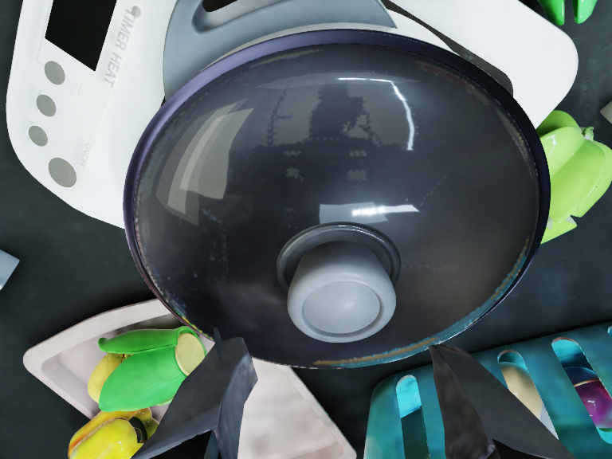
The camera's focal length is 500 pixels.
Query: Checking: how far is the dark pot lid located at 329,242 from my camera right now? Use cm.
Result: 12.7cm
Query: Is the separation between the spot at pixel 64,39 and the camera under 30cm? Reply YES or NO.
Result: YES
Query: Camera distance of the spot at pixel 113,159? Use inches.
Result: 7.8in
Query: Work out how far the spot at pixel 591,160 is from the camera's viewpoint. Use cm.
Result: 19.4cm
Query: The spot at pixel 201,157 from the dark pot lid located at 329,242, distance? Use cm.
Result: 3.8cm
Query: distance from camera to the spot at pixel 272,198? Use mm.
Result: 121mm
